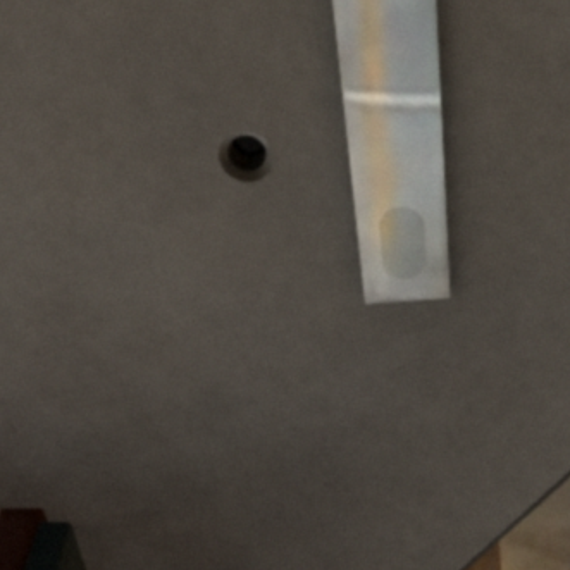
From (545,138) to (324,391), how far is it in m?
0.091

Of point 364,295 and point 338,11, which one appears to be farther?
point 364,295

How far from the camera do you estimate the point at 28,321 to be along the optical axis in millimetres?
274

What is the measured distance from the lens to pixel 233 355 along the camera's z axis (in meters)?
0.276

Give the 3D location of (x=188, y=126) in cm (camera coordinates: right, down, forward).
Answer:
(-2.2, -3.6, 24.2)

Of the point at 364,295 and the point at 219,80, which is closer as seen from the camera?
the point at 219,80

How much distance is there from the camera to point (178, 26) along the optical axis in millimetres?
230

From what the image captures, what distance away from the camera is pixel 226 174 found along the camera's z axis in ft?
0.813

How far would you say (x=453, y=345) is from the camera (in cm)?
26.9

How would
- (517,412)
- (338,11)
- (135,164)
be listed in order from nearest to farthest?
1. (338,11)
2. (135,164)
3. (517,412)

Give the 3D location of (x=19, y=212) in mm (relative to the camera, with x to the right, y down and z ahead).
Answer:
(-63, -17, 257)

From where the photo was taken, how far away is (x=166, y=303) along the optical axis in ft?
0.881

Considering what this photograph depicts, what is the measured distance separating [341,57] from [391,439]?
11.2 centimetres

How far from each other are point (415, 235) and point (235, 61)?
0.058 m

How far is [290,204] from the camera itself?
0.251m

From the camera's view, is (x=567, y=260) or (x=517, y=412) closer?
(x=567, y=260)

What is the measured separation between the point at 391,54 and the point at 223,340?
0.292 feet

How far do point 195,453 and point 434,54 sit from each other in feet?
0.438

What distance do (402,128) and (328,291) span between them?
49 mm

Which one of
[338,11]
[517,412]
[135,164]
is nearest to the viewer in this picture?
[338,11]

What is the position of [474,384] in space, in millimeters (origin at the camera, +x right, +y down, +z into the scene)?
(51, 27, 275)

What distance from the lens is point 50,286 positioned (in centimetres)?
26.8

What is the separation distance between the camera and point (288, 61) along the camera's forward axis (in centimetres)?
23.2
